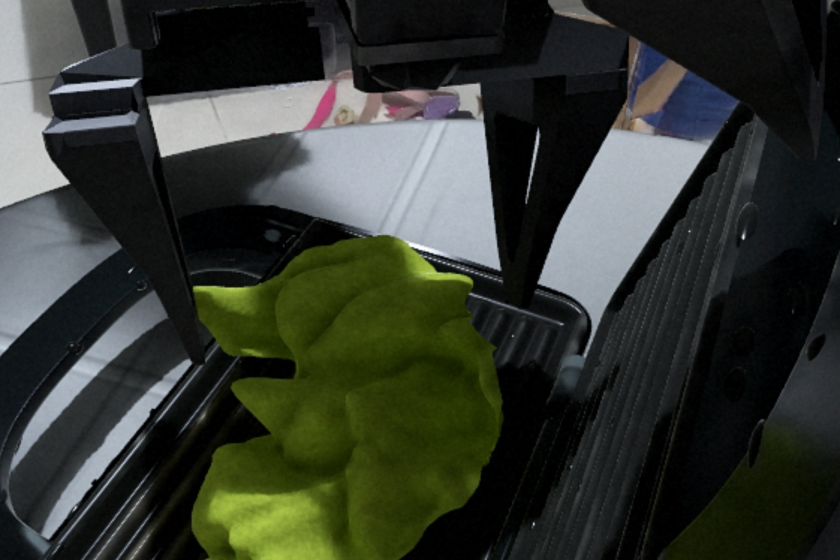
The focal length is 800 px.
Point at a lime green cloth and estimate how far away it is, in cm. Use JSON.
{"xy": [321, 493], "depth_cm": 24.1}
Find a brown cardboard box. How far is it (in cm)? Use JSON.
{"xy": [652, 90], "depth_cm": 155.2}
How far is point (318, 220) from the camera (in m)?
0.36
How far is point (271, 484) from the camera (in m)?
0.24
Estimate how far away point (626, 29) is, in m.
0.10
